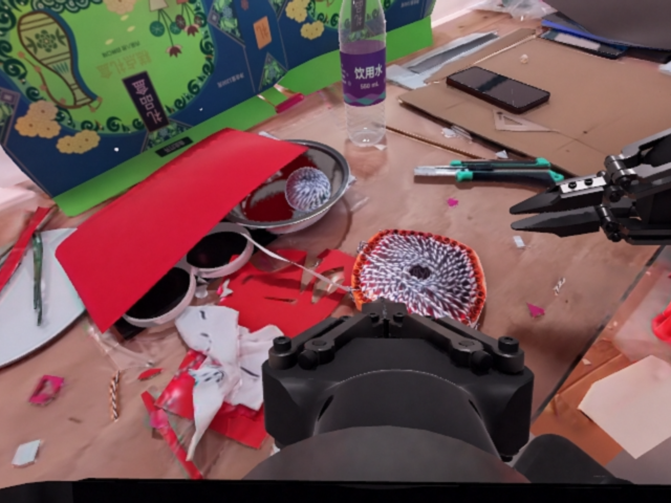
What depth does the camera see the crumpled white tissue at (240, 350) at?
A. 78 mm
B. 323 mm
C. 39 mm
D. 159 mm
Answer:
B
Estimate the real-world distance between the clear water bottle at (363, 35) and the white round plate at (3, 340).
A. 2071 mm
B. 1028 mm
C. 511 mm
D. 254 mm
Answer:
C
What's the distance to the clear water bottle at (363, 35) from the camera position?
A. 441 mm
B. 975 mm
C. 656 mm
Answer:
A
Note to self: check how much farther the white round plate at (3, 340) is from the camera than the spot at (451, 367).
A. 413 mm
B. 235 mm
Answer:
B
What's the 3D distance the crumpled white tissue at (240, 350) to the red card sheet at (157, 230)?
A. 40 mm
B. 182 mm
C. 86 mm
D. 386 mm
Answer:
B
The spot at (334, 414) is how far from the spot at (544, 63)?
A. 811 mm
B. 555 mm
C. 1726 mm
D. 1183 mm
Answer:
A
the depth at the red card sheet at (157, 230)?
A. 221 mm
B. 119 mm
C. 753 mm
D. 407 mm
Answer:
D
